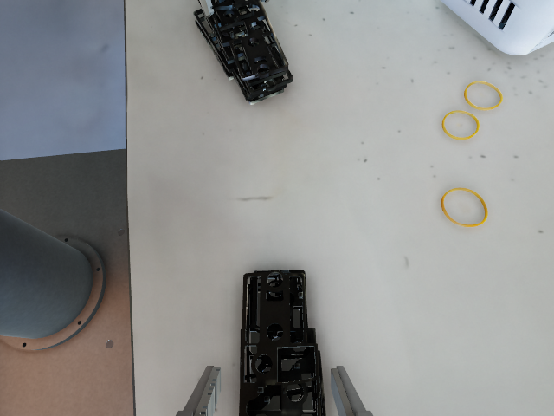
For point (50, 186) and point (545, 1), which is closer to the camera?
point (545, 1)

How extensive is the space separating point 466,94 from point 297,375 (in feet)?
0.85

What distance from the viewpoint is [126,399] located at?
535 mm

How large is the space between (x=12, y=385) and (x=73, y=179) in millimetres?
369

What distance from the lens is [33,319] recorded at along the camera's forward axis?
495 mm

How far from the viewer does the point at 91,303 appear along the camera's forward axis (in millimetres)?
585

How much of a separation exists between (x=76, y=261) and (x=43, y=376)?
0.19 metres

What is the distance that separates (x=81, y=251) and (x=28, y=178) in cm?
22.3

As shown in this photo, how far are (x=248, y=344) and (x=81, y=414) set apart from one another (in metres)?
0.49

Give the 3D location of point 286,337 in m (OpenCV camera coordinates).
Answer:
(0.006, 0.076, 0.204)

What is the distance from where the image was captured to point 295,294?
0.713 feet

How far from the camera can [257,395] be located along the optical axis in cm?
19.2

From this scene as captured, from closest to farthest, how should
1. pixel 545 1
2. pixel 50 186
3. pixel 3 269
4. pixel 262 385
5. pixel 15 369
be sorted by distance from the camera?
pixel 262 385
pixel 545 1
pixel 3 269
pixel 15 369
pixel 50 186

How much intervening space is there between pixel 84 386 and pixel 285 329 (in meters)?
0.50

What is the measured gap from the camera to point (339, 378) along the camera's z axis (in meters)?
0.17

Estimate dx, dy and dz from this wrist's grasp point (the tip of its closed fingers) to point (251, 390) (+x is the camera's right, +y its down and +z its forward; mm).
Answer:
(-13, 13, 13)

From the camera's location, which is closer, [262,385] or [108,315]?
[262,385]

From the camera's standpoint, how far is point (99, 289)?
1.950ft

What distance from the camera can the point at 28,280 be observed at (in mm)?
455

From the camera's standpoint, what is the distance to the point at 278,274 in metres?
0.23

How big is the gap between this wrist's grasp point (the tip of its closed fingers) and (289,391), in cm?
2.7

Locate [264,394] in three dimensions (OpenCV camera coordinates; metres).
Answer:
(-0.007, 0.107, 0.199)

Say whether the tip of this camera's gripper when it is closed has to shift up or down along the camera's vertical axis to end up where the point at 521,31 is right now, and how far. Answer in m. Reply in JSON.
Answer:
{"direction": "up", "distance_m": 0.231}

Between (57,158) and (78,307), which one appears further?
(57,158)

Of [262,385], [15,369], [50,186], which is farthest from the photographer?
[50,186]

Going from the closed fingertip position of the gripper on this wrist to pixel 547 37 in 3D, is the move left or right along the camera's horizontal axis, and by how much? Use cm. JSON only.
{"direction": "right", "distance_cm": 22.7}

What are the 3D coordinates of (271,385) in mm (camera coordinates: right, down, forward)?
(-3, 102, 200)
